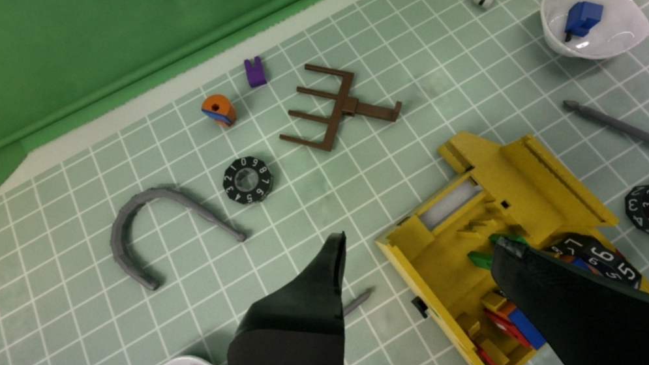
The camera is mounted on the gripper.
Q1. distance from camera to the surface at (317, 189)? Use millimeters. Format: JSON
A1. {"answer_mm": 303}

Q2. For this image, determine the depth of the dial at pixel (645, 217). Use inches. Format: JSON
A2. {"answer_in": 10.0}

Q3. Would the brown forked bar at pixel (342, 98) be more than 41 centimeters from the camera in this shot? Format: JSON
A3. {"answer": false}

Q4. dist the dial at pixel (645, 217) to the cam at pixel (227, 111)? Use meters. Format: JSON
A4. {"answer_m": 0.537}

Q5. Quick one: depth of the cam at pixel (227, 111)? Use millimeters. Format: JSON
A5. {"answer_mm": 296}

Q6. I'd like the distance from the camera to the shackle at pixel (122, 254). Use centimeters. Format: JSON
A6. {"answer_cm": 29.3}

